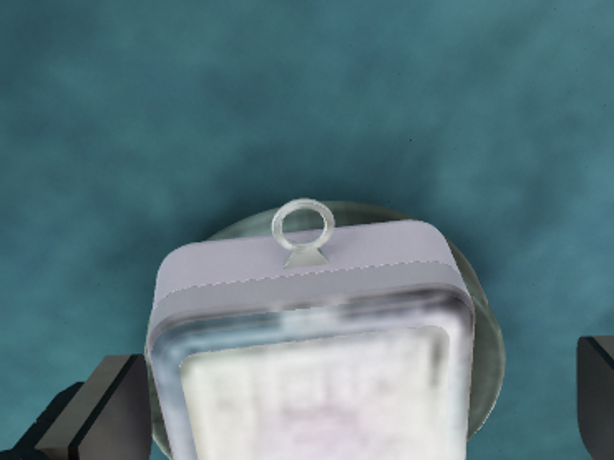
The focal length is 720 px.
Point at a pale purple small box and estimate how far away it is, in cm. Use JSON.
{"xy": [259, 384], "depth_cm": 13.4}
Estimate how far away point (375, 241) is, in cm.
14.2
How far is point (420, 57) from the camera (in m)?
0.152
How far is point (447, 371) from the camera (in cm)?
13.8
